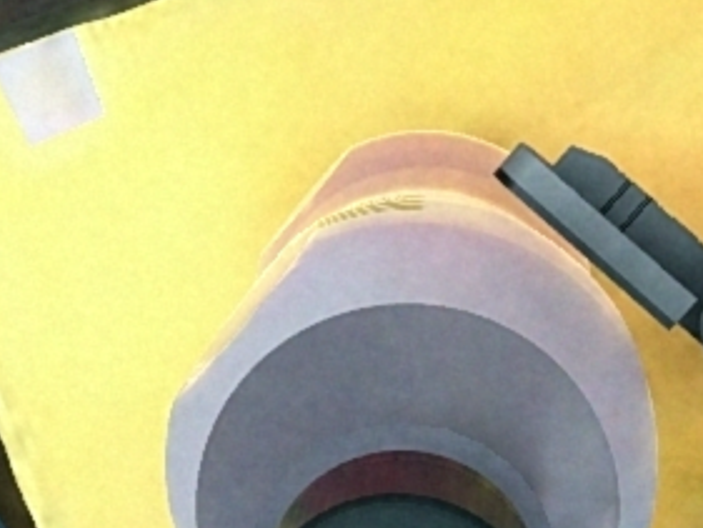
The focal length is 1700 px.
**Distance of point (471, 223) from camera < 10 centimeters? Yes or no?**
no

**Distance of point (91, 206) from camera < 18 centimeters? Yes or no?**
no

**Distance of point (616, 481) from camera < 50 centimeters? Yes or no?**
yes

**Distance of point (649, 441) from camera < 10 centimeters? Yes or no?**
no

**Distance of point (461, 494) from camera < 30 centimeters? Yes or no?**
yes

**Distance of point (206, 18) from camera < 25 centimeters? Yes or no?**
no

